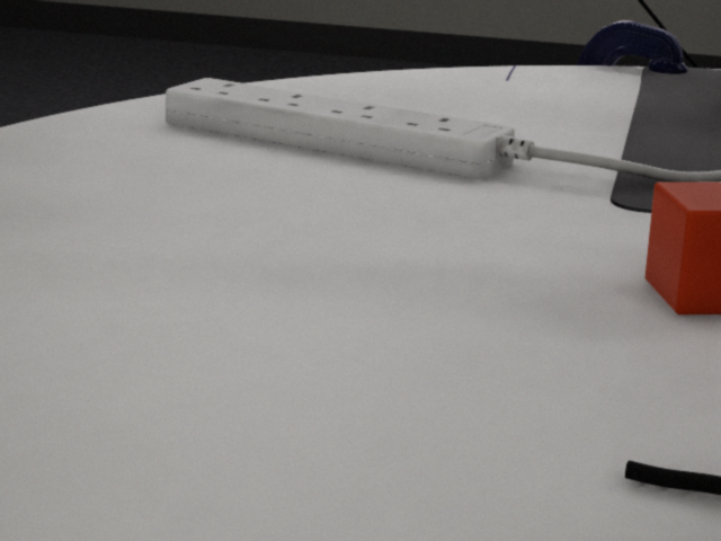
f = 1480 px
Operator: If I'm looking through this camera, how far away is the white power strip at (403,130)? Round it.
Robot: 90 cm.
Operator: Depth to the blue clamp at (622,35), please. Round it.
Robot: 122 cm.
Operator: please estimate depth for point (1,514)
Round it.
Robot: 48 cm.
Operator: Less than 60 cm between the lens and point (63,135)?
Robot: Nope.
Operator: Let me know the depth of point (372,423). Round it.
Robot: 56 cm.
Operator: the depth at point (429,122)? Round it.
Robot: 92 cm.
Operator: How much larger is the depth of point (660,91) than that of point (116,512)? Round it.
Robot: 64 cm.
